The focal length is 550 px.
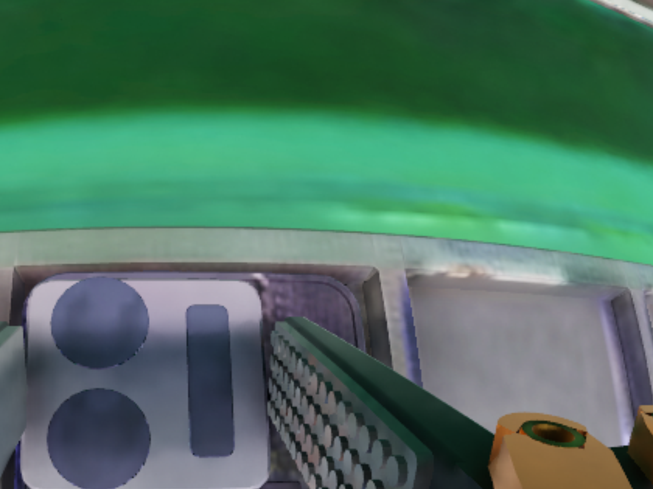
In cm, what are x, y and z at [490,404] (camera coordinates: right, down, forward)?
(4.5, 3.9, 14.0)

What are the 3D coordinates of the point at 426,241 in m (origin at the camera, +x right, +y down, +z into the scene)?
(0.026, -0.002, 0.145)

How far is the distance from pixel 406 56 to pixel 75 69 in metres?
0.130

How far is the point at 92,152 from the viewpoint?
0.162 m

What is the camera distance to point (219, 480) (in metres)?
0.098

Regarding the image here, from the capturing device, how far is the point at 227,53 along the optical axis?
199 mm

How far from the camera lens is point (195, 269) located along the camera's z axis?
12.5 centimetres

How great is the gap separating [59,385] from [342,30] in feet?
0.604

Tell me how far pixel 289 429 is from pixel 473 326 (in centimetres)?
7.2

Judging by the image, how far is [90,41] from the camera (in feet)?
0.611

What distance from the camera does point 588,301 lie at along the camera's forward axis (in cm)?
16.8

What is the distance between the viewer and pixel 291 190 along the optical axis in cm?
17.6

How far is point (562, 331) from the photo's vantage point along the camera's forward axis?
6.26 inches

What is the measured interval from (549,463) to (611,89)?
29.8cm

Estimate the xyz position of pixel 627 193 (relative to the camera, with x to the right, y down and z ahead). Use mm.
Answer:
(141, -31, 237)

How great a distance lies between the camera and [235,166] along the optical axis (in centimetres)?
17.4
